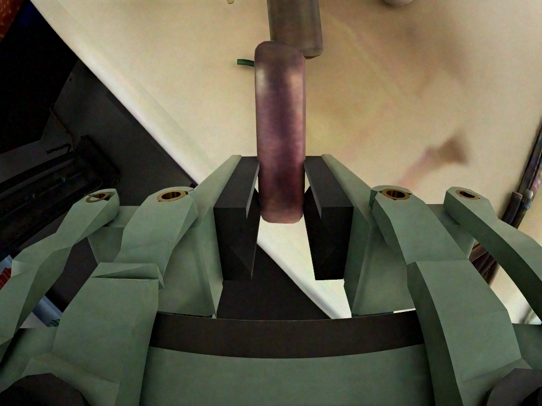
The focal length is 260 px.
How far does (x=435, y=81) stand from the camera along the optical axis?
12.4 centimetres

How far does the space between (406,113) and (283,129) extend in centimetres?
9.3

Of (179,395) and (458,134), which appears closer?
(179,395)

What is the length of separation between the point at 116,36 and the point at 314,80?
13.3 cm

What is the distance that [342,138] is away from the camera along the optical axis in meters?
0.144

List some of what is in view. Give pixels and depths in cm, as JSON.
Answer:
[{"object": "pink bar", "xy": [278, 54], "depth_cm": 7.9}]

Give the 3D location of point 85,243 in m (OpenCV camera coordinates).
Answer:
(-1.104, 0.241, 1.250)

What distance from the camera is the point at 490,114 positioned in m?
0.125

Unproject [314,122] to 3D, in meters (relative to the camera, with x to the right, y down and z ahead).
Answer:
(0.025, -0.046, 0.142)

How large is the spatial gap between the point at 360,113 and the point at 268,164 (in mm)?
77

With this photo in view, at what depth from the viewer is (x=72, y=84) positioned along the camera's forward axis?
0.555 m

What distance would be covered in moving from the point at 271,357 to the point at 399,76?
0.156 metres

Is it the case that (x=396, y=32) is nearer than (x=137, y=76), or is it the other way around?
(x=396, y=32)

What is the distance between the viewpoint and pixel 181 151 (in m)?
0.154

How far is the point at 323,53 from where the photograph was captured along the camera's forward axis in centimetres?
12.5

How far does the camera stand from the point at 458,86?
12.2cm

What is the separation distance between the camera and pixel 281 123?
0.089 meters

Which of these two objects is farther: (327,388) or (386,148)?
(386,148)
